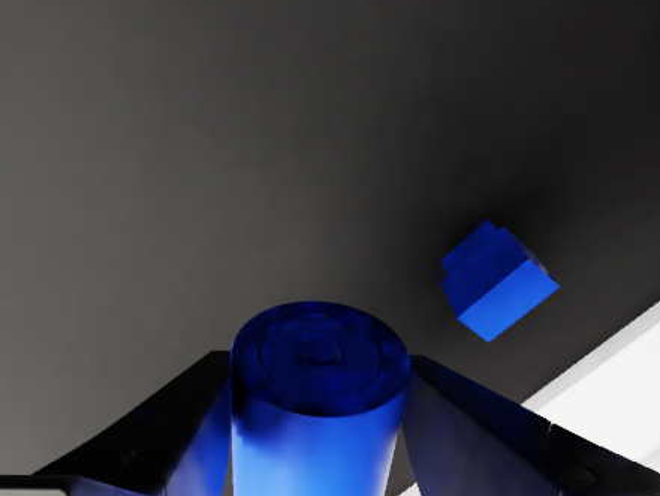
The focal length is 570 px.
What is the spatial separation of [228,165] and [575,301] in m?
0.11

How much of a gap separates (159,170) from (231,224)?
0.02 meters

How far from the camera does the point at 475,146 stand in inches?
5.74

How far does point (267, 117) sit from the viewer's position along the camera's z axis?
13.6 cm

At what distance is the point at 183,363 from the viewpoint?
16.9cm

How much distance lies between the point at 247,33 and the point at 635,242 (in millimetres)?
117

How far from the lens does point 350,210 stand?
0.494ft

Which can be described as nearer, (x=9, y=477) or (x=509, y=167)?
(x=9, y=477)

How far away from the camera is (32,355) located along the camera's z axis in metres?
0.16

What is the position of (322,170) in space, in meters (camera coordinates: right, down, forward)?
(-0.003, -0.019, 0.144)

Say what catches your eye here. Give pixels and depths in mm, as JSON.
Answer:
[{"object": "thick blue cylinder", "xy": [300, 399], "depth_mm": 91}]

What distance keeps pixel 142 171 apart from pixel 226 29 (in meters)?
0.04

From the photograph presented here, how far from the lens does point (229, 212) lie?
147mm

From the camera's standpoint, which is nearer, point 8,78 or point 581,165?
point 8,78

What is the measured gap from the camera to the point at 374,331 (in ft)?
0.36

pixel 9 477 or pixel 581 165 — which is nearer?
pixel 9 477

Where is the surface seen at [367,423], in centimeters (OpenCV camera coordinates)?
(0.6, 2.9, 9.2)

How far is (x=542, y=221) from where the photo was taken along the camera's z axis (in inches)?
6.24
